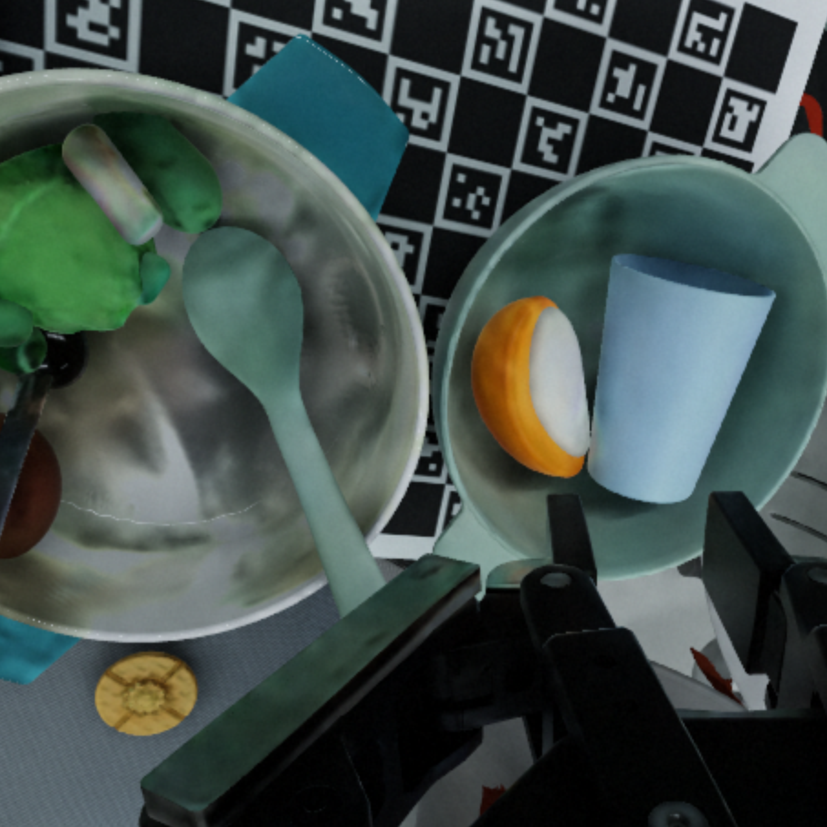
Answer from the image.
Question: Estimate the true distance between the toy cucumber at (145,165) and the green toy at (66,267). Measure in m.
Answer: ~0.033 m.

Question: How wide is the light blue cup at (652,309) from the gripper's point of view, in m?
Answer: ~0.041 m.

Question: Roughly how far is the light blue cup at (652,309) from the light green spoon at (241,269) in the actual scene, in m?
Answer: ~0.113 m.

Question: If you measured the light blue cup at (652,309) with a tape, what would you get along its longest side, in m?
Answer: ~0.078 m.

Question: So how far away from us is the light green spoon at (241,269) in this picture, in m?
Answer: ~0.217 m.

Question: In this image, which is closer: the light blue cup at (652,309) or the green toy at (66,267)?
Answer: The green toy.

